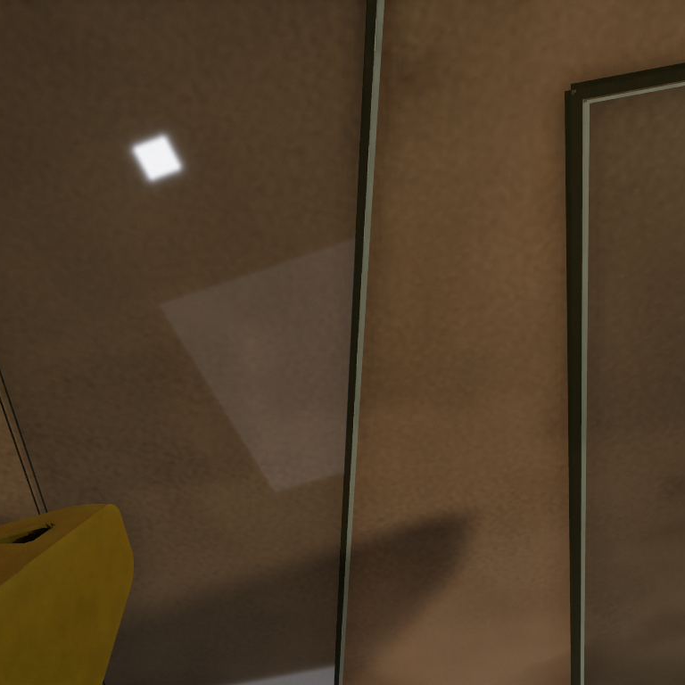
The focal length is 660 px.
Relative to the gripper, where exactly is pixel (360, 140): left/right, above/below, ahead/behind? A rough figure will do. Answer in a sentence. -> To bring the fingertips to pixel (360, 140), the gripper must move 1 cm left, 5 cm up and 1 cm forward.
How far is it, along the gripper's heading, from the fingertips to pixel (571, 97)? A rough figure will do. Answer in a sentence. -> Counting only the direction the gripper points, pixel (571, 97) is ahead of the jaw tips by 1 cm.
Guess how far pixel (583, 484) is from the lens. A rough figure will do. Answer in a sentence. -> From the viewpoint of this photo, pixel (583, 484) is 11 cm away.
